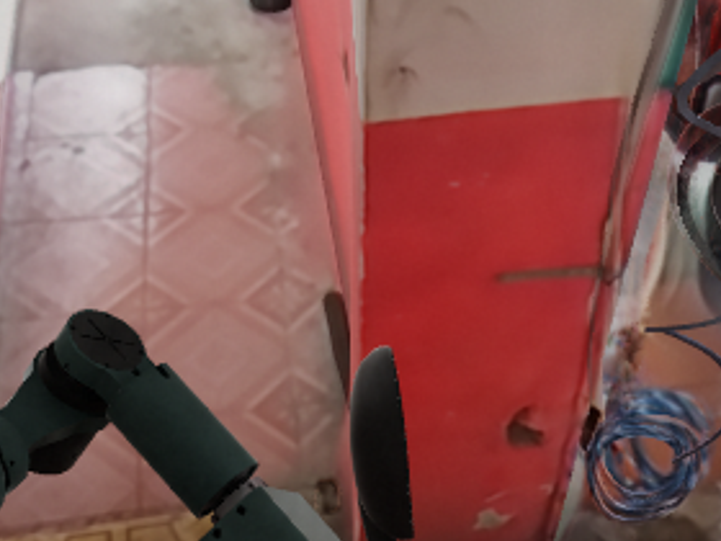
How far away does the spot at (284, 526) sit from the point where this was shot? 56.7 centimeters
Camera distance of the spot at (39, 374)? 66.9 centimeters
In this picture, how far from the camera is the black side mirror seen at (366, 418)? 77.9 centimeters
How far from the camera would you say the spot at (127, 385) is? 64.5 centimeters
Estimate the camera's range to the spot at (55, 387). 66.1 centimeters
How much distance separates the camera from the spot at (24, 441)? 62.5 centimeters
